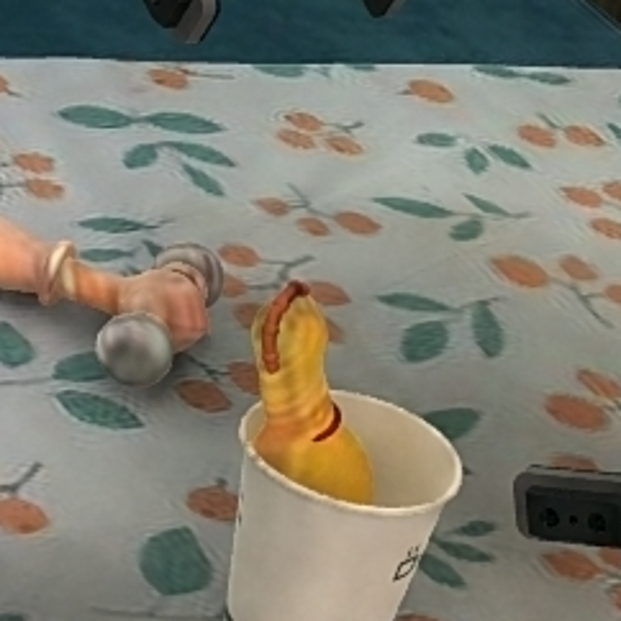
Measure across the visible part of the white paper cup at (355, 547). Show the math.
Physical span ≈ 6.3 cm
Endpoints: (233, 537), (423, 553)
Span in pixels = √((423 − 233)² + (553 − 537)²) = 191 px
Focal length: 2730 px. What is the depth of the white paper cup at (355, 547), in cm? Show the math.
Depth = focal length × physical span / span in pixels = 2730 × 6.3 / 191 = 90.0 cm
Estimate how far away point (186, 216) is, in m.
1.209
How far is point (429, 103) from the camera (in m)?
1.394
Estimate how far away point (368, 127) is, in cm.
134.8
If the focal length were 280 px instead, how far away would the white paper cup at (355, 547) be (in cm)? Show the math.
Depth = focal length × physical span / span in pixels = 280 × 6.3 / 191 = 9.2 cm
